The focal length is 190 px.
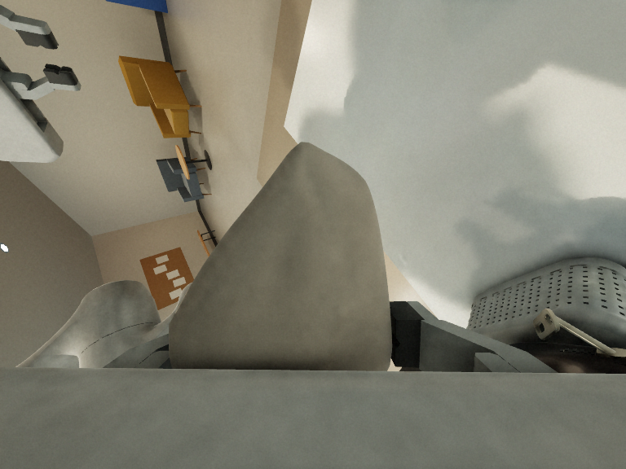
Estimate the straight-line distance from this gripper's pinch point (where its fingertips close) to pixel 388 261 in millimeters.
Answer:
1214

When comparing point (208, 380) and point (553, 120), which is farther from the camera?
point (553, 120)

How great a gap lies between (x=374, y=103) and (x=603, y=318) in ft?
0.74

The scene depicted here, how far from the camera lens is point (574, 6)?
10.4 cm

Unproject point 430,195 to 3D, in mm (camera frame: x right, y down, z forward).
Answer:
(118, -39, 190)

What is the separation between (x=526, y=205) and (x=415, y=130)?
0.11 metres

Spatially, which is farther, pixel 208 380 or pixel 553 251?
pixel 553 251

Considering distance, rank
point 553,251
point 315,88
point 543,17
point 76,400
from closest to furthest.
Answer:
point 76,400 < point 543,17 < point 553,251 < point 315,88

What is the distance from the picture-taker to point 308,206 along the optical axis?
63mm

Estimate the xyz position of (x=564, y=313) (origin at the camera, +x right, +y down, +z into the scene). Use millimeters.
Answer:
(137, 43, 104)

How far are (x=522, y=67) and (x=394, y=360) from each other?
19.5 centimetres

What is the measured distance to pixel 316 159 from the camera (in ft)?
0.28

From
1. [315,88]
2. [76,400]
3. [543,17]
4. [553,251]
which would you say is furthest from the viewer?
[315,88]

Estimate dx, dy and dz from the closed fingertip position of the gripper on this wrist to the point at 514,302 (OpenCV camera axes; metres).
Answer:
(0.145, 0.013, 0.054)

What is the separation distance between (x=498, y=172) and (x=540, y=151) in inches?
0.90

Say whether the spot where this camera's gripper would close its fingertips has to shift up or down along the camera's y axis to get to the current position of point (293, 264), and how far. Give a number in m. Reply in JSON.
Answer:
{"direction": "up", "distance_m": 0.029}

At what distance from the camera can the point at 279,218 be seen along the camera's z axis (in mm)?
60

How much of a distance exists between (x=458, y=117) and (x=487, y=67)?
0.103 ft

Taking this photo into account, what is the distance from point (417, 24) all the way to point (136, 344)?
0.54 metres

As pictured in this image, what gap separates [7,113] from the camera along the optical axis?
181mm

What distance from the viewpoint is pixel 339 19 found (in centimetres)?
20.2

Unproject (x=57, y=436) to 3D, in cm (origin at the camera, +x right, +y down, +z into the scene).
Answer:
(-3.3, 2.6, 2.4)

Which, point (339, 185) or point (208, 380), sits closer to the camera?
point (208, 380)

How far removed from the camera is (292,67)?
4.197 feet

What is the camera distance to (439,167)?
17.7 centimetres

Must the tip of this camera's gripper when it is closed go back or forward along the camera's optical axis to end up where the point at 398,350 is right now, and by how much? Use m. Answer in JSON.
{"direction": "back", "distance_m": 0.019}

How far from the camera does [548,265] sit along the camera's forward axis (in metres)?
0.14
